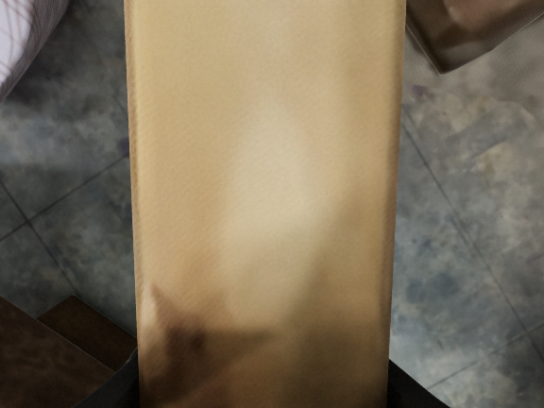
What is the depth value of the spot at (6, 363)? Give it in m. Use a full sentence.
Seen from the camera, the spot at (6, 363) lies at a depth of 0.174 metres.

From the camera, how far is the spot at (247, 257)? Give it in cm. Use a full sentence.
The camera is separated from the spot at (247, 257) by 6.5 centimetres.

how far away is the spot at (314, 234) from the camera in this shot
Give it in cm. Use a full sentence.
The depth of the spot at (314, 234) is 6.6 centimetres.

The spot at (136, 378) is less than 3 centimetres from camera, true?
No.

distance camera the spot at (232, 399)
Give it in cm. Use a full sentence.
From the viewpoint of this photo, the spot at (232, 399) is 6.9 centimetres away.

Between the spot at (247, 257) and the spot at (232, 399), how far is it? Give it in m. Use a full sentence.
In the real scene, the spot at (232, 399) and the spot at (247, 257) are separated by 0.030 metres, point to point.

